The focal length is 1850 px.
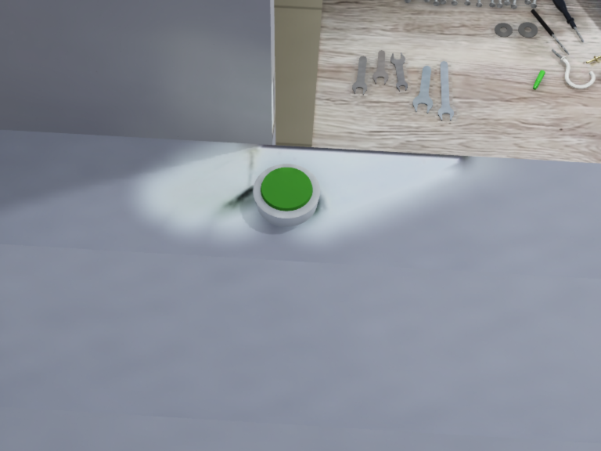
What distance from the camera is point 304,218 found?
1970 mm

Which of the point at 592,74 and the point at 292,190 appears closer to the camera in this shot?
the point at 292,190

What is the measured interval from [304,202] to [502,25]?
1.398 ft

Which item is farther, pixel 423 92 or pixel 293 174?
pixel 423 92

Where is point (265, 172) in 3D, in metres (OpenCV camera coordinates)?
(-0.037, -0.057, 1.987)

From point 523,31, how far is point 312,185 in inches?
16.07

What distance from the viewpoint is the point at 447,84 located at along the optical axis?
86.00 inches

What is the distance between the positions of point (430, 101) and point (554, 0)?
0.217 m

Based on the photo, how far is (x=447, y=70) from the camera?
219.7 cm

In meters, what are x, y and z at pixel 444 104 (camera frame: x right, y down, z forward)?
(0.169, -0.142, 2.168)

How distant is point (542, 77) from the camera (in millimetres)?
2189

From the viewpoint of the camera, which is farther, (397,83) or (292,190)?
(397,83)

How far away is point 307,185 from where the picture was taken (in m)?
1.972

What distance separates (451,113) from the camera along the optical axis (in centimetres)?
216.0

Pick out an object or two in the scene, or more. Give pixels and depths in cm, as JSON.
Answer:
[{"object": "white screw hook", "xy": [570, 84], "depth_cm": 218.3}, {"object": "flat wrench", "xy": [425, 88], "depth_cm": 218.1}, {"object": "green-topped cylinder", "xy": [298, 187], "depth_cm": 197.0}]

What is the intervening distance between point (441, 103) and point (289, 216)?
1.009 feet

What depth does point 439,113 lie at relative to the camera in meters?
2.161

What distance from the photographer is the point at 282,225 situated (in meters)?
1.973
